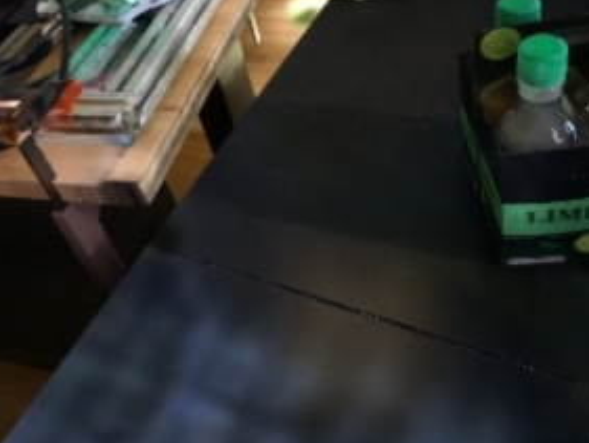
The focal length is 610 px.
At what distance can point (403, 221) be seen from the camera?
1.657 feet

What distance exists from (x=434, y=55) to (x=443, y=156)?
0.151 meters

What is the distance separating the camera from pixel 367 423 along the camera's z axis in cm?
41.1

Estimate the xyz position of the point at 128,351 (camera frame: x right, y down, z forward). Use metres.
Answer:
(-0.127, 0.095, 0.474)

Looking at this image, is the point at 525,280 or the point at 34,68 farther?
the point at 34,68

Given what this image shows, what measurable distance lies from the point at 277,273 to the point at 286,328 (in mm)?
49

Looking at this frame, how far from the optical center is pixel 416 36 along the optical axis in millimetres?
666

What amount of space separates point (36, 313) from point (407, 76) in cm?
91.9

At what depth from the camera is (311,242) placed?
1.669ft

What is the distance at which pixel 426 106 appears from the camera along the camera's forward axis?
23.17 inches

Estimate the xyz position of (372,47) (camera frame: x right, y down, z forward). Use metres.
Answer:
(0.086, -0.196, 0.669)

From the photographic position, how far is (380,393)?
421 millimetres

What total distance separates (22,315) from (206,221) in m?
0.833

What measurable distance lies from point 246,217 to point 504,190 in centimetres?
22.3

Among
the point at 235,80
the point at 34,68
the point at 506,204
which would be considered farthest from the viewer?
the point at 235,80

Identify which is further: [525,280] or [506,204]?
[525,280]

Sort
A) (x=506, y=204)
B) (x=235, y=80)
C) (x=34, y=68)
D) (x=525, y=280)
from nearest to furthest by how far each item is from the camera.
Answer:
(x=506, y=204) < (x=525, y=280) < (x=34, y=68) < (x=235, y=80)

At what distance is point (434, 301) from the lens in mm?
455

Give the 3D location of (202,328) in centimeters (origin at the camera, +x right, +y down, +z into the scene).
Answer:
(-7.1, 7.7, 47.5)

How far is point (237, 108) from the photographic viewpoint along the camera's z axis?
81.6 centimetres

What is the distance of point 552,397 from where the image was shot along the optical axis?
15.82 inches

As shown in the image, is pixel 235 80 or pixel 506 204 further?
pixel 235 80

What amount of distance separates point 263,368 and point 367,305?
0.087 metres
